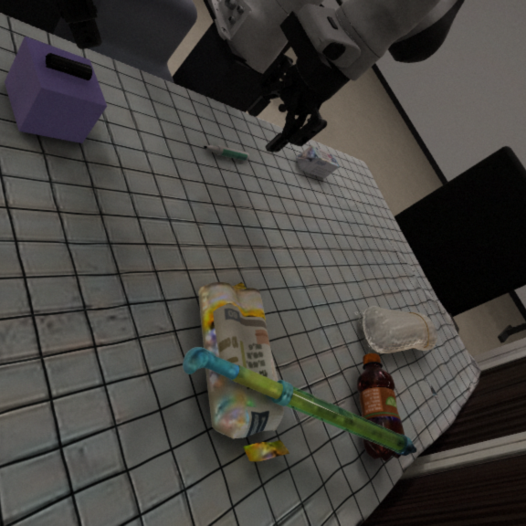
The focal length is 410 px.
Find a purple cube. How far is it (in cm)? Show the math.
Position in the image: (68, 101)
Edge pixels: (40, 135), (70, 53)
Size in the image = √((70 − 40)² + (135 − 53)²) = 87 px
Real size ≈ 9.7 cm
Distance = focal length × real size ÷ size in the image = 410 × 9.7 ÷ 87 = 45.7 cm
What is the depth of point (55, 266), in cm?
39.4
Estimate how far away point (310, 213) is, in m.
0.836
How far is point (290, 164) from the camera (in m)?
0.881
